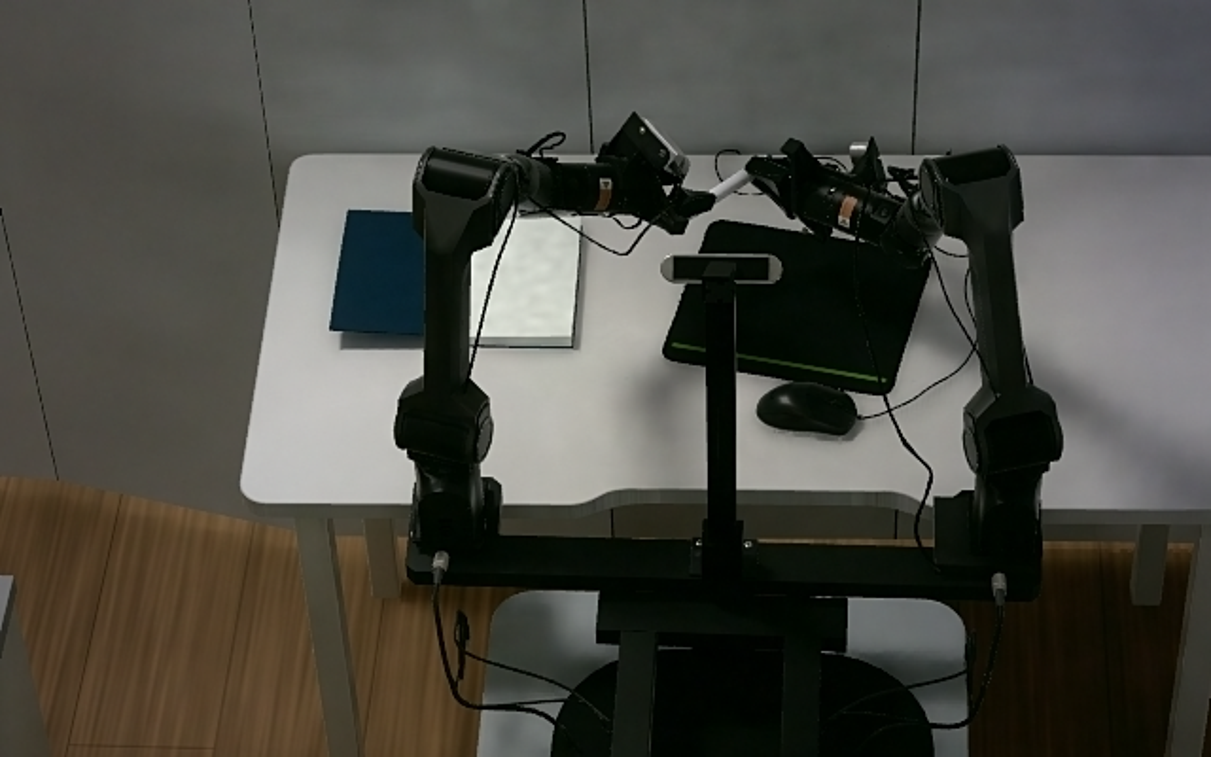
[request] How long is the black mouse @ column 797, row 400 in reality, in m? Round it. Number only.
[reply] 0.1
